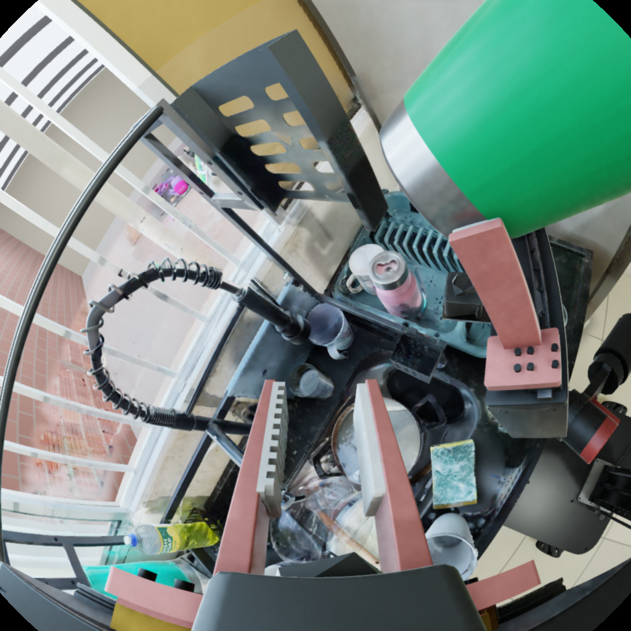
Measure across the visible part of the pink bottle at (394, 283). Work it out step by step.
True span ≈ 8.2 cm
Endpoints: (376, 293), (414, 274)
Span in the image = √((414 − 376)² + (293 − 274)²) = 42 px
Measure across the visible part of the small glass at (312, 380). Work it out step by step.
True span ≈ 6.3 cm
Endpoints: (300, 396), (320, 371)
Span in the image = √((320 − 300)² + (396 − 371)²) = 32 px
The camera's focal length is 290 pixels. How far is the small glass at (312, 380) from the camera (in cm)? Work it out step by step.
Depth = focal length × true span ÷ span in the image = 290 × 6.3 ÷ 32 = 57.1 cm
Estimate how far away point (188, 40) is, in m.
0.260
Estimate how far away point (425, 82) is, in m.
0.066
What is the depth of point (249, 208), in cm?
31.3
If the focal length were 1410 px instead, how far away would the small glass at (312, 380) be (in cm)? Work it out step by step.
Depth = focal length × true span ÷ span in the image = 1410 × 6.3 ÷ 32 = 277.6 cm
